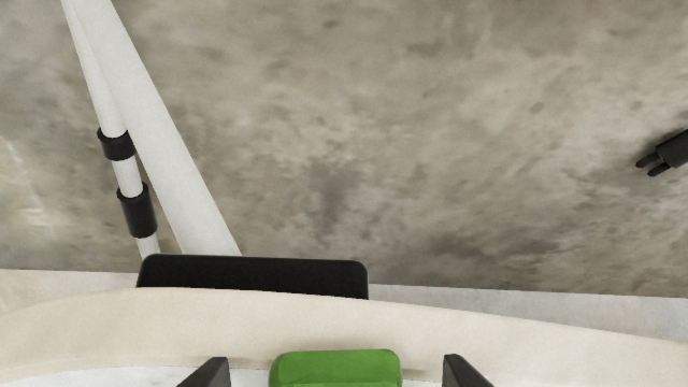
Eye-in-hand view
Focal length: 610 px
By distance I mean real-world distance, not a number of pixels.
Distance of pixel (410, 220) relative to pixel (202, 202)? -> 318 millimeters
How far from the camera would you say pixel (298, 2) is? -> 335 millimeters
which is nearer, pixel (202, 202) or pixel (247, 367) -> pixel (247, 367)
What's the depth of pixel (344, 41) in this frame? -> 355 millimeters
What is the distance between pixel (344, 41) and pixel (665, 46), measured point to point? -> 189 millimeters
which is nearer, pixel (410, 220) or pixel (203, 123) -> pixel (203, 123)
